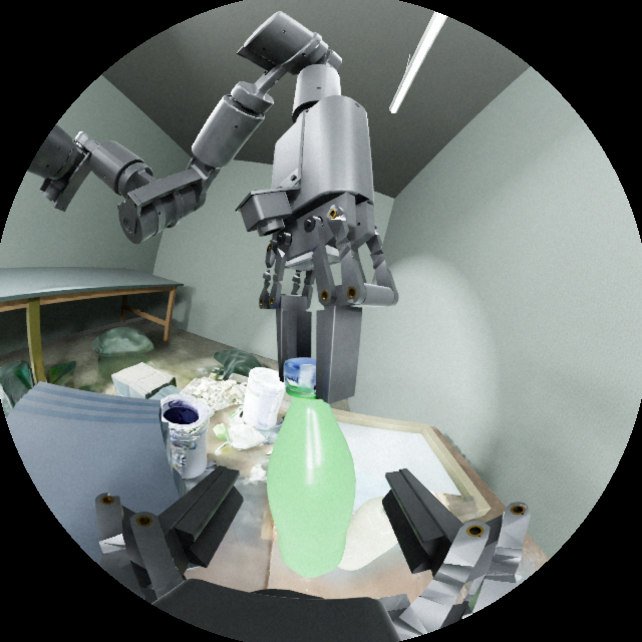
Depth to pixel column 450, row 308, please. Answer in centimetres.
117.2 centimetres
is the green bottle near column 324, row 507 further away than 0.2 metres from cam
no
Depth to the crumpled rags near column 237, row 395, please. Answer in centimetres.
68.8 centimetres
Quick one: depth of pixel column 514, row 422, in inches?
21.0 inches
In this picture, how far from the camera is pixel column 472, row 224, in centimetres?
106.1 centimetres
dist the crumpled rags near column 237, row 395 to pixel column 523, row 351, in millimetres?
1028 millimetres
